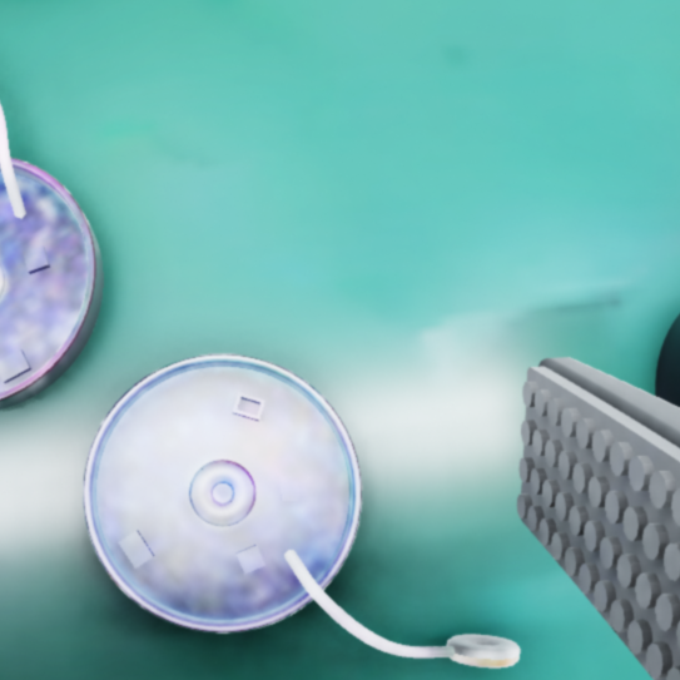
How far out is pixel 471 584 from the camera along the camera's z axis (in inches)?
7.37

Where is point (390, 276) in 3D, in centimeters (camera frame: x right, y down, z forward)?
(1.2, -1.6, 19.8)

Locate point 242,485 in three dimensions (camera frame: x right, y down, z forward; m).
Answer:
(-0.021, 0.032, 0.176)

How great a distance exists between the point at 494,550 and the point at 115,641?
93 mm

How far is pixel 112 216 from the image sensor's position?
0.628 ft

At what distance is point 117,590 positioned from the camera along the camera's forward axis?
0.176 metres

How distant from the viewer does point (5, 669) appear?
16.9 centimetres

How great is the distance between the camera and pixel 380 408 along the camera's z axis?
192mm

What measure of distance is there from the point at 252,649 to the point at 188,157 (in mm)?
120

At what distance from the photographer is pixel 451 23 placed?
0.213 metres

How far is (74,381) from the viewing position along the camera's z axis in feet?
0.601

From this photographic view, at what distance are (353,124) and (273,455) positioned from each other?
0.283 feet

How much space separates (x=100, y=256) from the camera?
0.186 meters

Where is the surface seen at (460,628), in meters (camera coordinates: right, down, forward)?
(0.030, 0.068, 0.185)

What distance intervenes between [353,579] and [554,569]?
0.050 metres

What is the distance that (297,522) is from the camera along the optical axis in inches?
7.02
